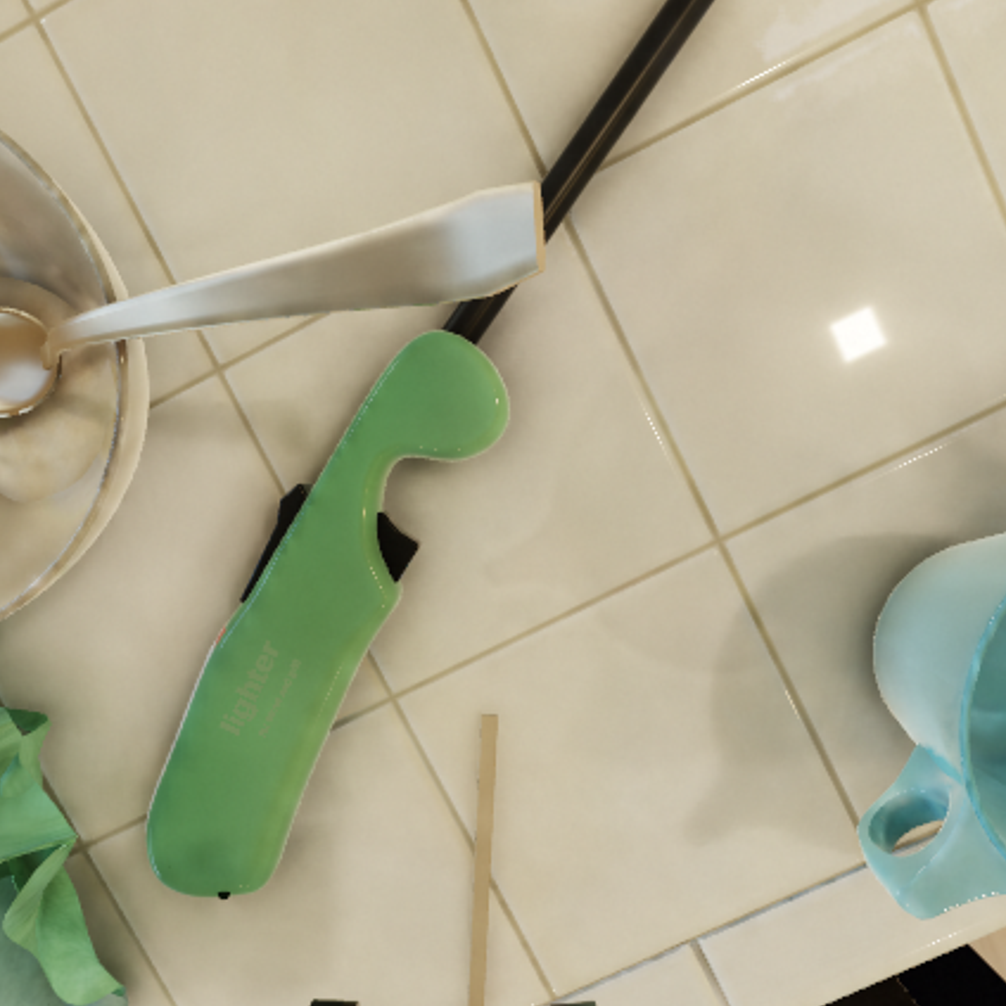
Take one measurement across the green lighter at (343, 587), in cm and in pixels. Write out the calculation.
Real size ≈ 4.0 cm
Endpoints: (265, 546), (391, 612)
Size in pixels = √((391 - 265)² + (612 - 546)²) = 142 px
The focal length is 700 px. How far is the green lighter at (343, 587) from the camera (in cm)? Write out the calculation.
Depth = focal length · real size / size in pixels = 700 · 4.0 / 142 = 19.7 cm
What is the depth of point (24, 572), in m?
0.18
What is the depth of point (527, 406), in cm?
20.7
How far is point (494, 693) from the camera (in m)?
0.22
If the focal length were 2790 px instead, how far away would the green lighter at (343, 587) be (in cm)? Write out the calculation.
Depth = focal length · real size / size in pixels = 2790 · 4.0 / 142 = 78.6 cm
